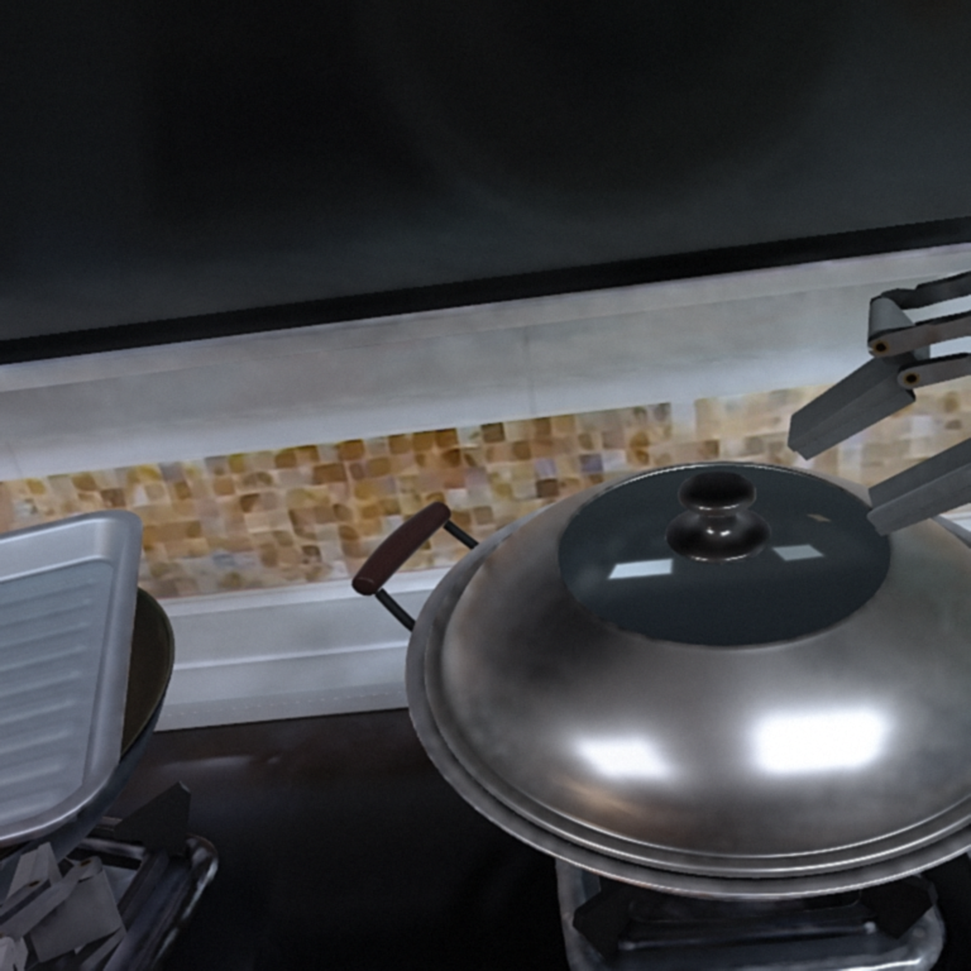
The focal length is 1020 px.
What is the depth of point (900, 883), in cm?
59.4
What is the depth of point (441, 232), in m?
0.657
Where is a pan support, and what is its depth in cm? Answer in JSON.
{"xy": [612, 933], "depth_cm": 62.7}
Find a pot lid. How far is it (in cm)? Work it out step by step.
Location: (683, 640)
Edge pixels: (697, 461), (697, 874)
Span in pixels = 874 - 461 = 413 px
Actual span ~ 23.2 cm
Depth = focal length * actual span / span in pixels = 1020 * 23.2 / 413 = 57.3 cm
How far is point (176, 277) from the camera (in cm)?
68.2
